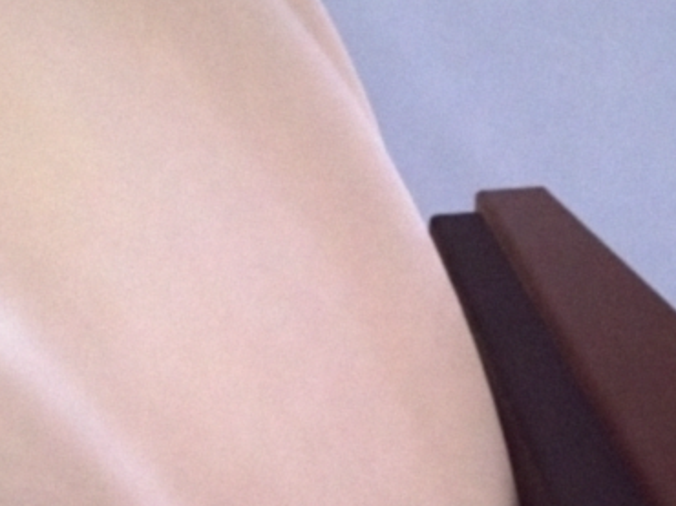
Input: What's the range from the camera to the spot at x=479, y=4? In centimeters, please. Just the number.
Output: 21.3
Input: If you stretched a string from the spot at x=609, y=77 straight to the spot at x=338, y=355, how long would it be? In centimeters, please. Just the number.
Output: 20.9
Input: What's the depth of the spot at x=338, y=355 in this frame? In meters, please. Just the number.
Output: 0.028
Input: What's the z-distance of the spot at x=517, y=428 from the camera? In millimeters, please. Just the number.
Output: 40
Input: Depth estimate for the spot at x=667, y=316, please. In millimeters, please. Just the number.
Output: 46
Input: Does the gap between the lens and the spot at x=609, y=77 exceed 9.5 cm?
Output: yes
